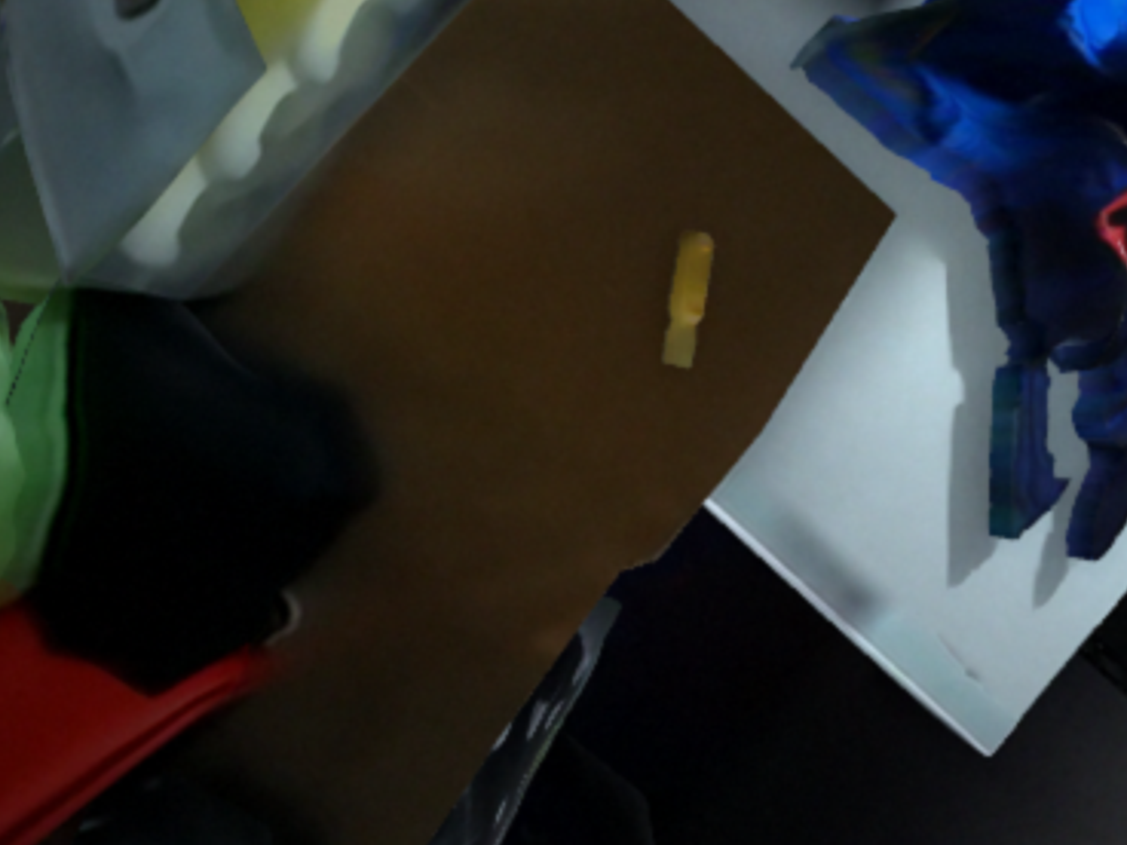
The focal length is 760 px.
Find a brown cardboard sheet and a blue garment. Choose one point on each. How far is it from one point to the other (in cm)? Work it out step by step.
Brown cardboard sheet: at (359, 736), depth ≈ 32.4 cm
Blue garment: at (1070, 87), depth ≈ 32.8 cm
Offset in the image plane ≈ 41.5 cm
Depth offset = 32.8 - 32.4 = 0.4 cm
Straight-line distance = √(offset in the image plane² + depth offset²) = √(41.5² + 0.4²) = 41.5 cm
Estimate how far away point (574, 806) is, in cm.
76.3
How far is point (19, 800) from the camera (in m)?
0.275
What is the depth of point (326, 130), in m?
0.324
